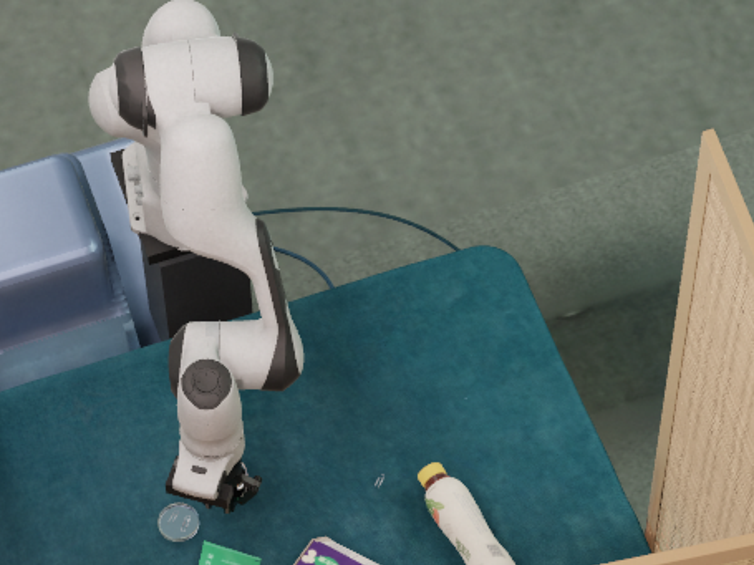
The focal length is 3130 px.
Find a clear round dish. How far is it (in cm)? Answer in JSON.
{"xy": [174, 536], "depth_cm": 456.4}
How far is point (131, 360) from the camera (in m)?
4.714
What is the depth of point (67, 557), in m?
4.552
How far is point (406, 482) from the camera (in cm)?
460.3
